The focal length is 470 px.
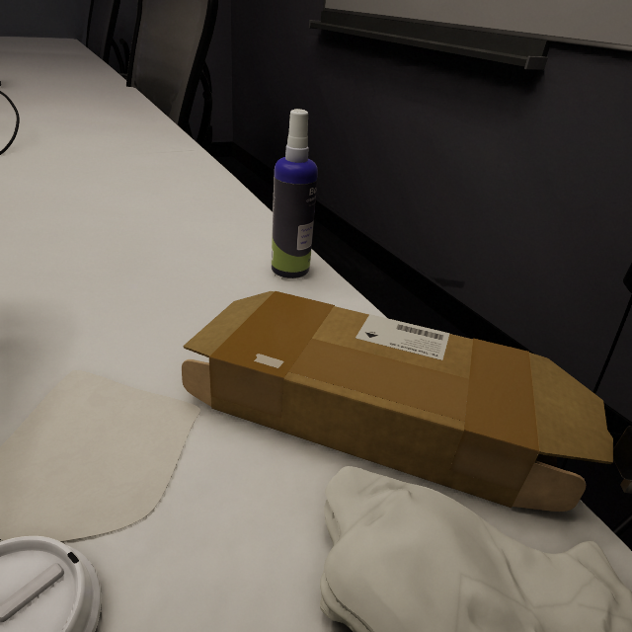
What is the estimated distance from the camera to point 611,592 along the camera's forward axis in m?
0.279

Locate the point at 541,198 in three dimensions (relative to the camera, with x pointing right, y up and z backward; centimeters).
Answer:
(66.9, 34.7, -140.8)

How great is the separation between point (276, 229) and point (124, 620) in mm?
409

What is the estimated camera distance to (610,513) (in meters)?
1.184

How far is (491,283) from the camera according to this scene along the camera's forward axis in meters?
1.642

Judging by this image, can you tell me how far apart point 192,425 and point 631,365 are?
131.4 centimetres

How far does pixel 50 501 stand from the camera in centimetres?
31.5

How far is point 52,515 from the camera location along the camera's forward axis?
0.306 metres

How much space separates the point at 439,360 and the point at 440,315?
155.1 cm

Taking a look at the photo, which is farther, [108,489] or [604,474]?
[604,474]

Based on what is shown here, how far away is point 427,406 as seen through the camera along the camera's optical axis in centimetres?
33.4

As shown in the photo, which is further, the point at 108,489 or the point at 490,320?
the point at 490,320

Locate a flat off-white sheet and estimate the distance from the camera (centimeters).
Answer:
[82, 431], 36.4 centimeters

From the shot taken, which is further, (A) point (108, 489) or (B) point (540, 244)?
(B) point (540, 244)

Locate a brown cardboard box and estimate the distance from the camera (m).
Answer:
(497, 402), 0.344 m

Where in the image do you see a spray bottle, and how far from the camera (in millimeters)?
(287,251), 568 millimeters

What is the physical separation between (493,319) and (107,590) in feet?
5.209

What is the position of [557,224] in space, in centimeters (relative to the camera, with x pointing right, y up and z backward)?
(70.3, 26.6, -138.2)

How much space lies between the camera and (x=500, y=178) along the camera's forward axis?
1.518 metres

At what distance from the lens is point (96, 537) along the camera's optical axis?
298mm
